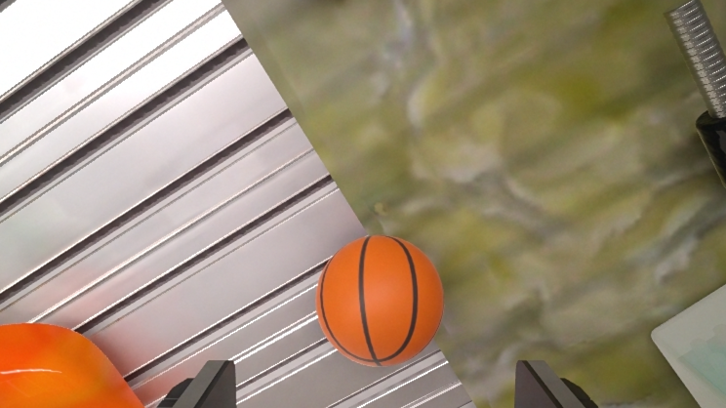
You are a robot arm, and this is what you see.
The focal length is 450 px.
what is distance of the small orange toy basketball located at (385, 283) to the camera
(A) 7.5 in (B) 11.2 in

(A) 7.5 in

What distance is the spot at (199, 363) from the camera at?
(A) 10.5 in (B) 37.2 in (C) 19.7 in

(A) 10.5 in

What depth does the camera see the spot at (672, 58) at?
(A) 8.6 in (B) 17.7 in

(A) 8.6 in

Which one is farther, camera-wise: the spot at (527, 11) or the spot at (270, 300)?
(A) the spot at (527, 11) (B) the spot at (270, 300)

(B) the spot at (270, 300)

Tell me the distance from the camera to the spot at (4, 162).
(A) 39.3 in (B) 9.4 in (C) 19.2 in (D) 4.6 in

(B) 9.4 in

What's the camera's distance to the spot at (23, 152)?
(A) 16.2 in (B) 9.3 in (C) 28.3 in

(B) 9.3 in

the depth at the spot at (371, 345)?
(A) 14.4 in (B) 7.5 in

(B) 7.5 in

